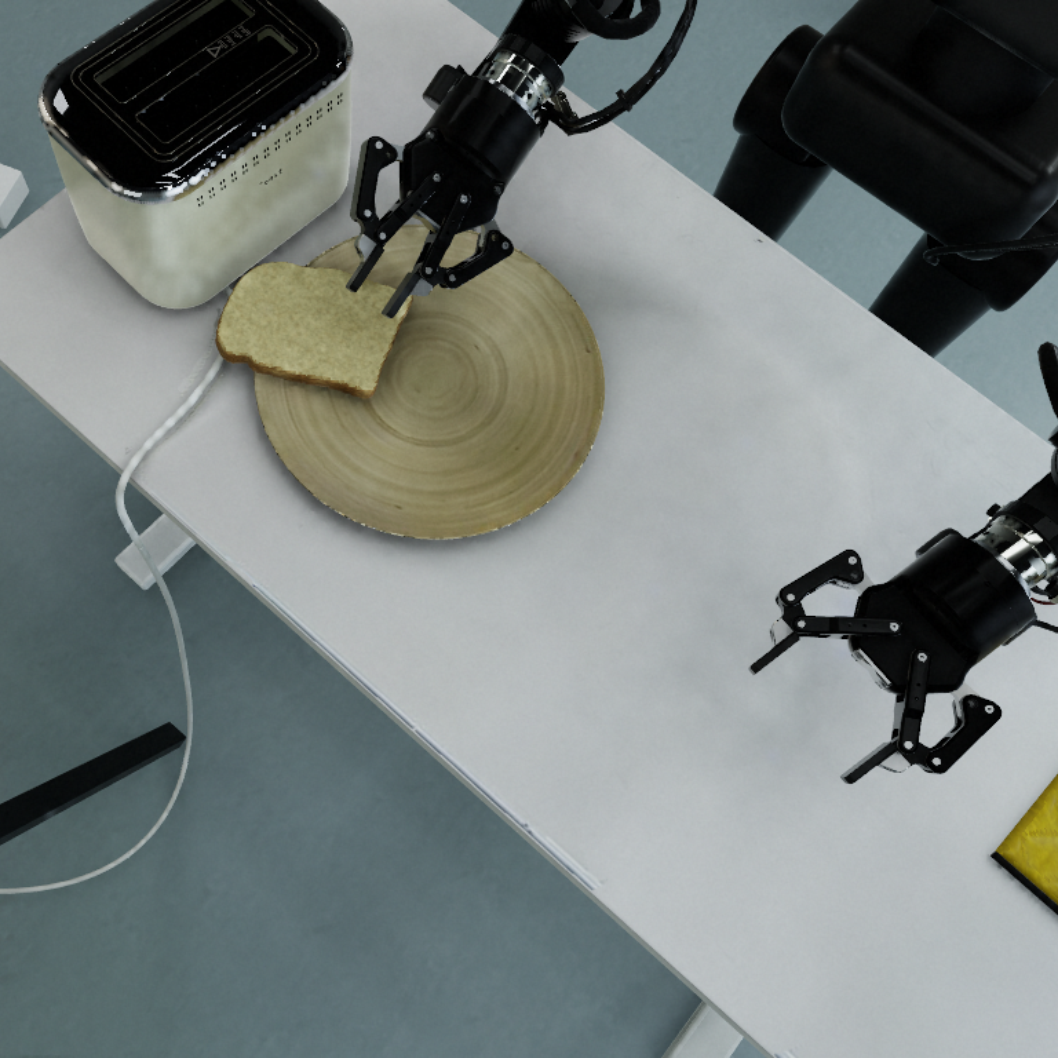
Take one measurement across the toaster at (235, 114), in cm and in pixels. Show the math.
True size ≈ 26.8 cm
Edges: (77, 218), (351, 39)
Size in the image = √((351 - 77)² + (218 - 39)²) = 327 px
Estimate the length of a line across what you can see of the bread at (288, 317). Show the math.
True size ≈ 14.4 cm
Edges: (228, 298), (389, 351)
Size in the image = √((389 - 228)² + (351 - 298)²) = 169 px
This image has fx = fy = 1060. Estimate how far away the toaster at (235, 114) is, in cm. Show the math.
Distance = focal length × true size / size in the image = 1060 × 26.8 / 327 = 86.9 cm
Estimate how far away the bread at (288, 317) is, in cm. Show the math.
Distance = focal length × true size / size in the image = 1060 × 14.4 / 169 = 90.3 cm
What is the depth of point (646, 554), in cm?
90.1
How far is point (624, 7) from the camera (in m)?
0.770
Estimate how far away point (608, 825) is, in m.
0.822
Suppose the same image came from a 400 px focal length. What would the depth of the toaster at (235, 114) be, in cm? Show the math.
Distance = focal length × true size / size in the image = 400 × 26.8 / 327 = 32.8 cm
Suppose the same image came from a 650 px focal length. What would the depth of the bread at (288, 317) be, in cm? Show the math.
Distance = focal length × true size / size in the image = 650 × 14.4 / 169 = 55.4 cm
